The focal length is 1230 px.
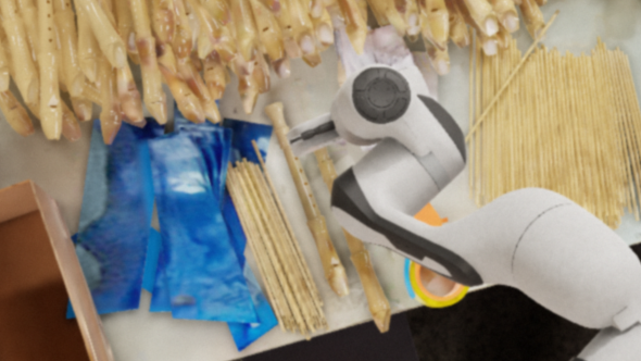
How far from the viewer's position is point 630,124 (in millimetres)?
1976

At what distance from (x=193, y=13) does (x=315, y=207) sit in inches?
13.77

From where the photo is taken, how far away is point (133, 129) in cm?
193.9

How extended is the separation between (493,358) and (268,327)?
78.6 centimetres

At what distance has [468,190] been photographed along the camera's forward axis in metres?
1.952

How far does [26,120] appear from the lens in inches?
74.74

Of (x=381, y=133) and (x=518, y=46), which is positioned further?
(x=518, y=46)

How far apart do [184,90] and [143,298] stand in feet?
1.066

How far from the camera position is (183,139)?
192.4 cm

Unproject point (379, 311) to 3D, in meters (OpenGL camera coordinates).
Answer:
(0.090, -0.200, -1.882)

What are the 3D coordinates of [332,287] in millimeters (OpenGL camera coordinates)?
(19, -164, -1891)

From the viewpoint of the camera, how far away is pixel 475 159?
1956mm

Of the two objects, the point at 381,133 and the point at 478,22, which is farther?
the point at 478,22

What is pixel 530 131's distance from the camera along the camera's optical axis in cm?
195.6

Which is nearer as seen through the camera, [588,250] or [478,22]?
[588,250]

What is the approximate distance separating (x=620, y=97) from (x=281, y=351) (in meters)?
0.692

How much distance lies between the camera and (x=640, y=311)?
1.235 m
